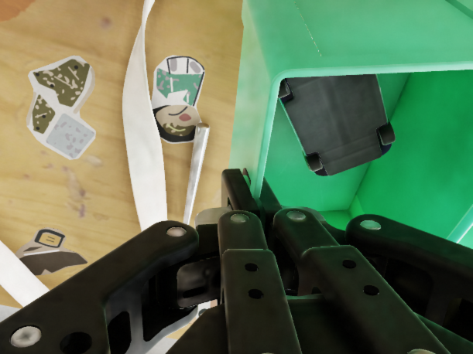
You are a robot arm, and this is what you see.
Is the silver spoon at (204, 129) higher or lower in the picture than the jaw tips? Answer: higher
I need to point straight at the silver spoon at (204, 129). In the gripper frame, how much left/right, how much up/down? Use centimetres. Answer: left: 0.2 centimetres, down: 1.2 centimetres
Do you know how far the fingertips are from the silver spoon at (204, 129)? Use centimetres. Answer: about 11.9 centimetres
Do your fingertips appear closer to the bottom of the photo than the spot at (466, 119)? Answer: yes
